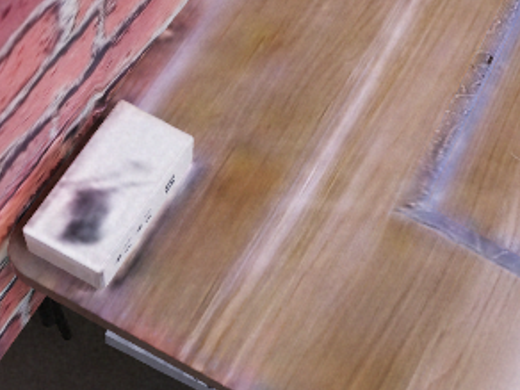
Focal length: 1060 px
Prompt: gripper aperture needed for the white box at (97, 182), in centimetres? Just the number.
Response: 8.0

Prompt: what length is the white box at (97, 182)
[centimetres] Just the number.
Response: 14.4

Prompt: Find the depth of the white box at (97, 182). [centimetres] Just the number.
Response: 85.2

